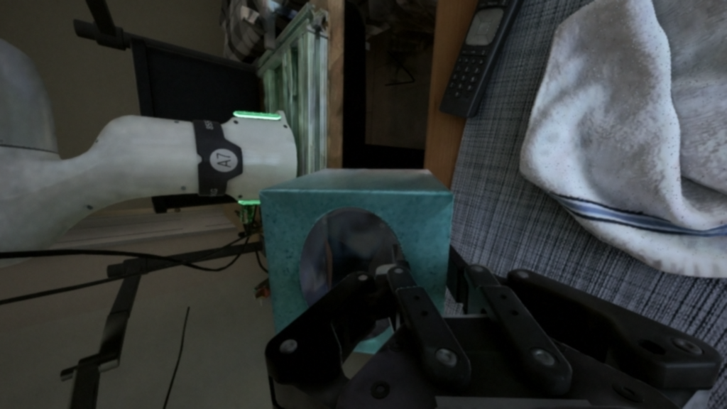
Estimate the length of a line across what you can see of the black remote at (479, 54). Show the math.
Real size ≈ 4.7 cm
Opposite edges: (461, 46), (496, 62)
Apparent size = sqrt((496 - 461)^2 + (62 - 46)^2) = 38 px
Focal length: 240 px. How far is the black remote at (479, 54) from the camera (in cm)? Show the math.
Depth = focal length * real size / apparent size = 240 * 4.7 / 38 = 29.7 cm
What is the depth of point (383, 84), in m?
1.30
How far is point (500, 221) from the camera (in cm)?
29.7
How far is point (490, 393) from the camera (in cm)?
5.9
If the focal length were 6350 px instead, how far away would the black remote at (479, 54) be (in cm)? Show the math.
Depth = focal length * real size / apparent size = 6350 * 4.7 / 38 = 785.4 cm
